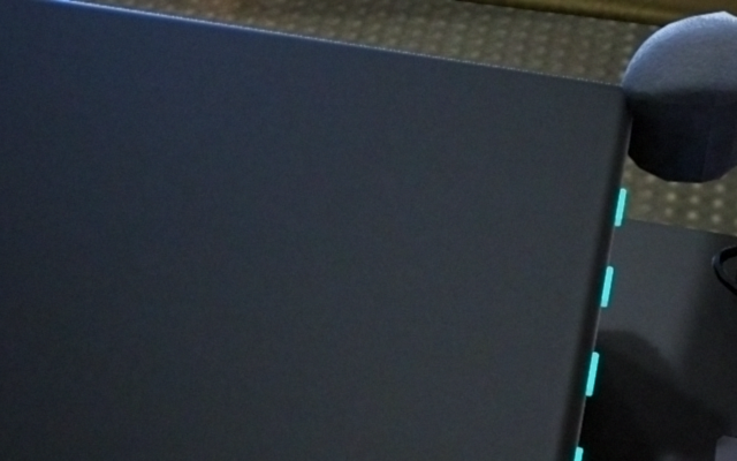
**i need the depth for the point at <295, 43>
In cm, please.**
The depth at the point at <295, 43> is 86.3 cm.

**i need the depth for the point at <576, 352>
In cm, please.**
The depth at the point at <576, 352> is 72.3 cm.

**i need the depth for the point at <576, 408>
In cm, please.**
The depth at the point at <576, 408> is 70.4 cm.

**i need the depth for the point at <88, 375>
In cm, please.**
The depth at the point at <88, 375> is 70.2 cm.

